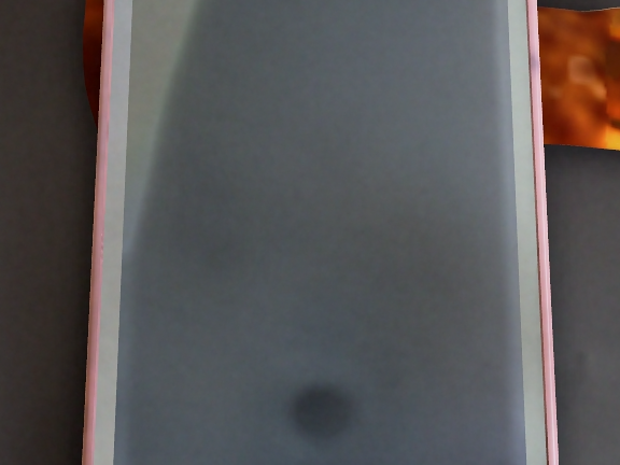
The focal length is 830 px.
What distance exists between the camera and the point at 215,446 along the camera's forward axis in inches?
4.74

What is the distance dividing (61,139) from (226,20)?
0.04 meters

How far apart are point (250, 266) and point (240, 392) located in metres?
0.02

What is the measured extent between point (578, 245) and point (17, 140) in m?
0.10

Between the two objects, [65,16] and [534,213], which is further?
[65,16]

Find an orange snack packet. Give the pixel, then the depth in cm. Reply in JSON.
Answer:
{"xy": [597, 66], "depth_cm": 14.2}

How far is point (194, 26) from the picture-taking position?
0.13 meters

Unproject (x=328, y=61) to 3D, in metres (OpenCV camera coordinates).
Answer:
(0.003, -0.027, 0.130)

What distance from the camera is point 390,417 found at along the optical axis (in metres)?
0.12

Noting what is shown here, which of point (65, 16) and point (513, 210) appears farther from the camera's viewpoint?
point (65, 16)

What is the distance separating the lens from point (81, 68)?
0.506 feet

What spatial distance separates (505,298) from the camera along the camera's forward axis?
0.12 meters

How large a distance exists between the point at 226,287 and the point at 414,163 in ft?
0.11

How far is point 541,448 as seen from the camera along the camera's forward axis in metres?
0.12

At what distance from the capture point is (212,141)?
0.13 metres

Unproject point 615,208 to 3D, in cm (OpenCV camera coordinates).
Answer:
(5.4, -0.4, 14.5)

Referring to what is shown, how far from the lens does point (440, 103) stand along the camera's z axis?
12.8 cm
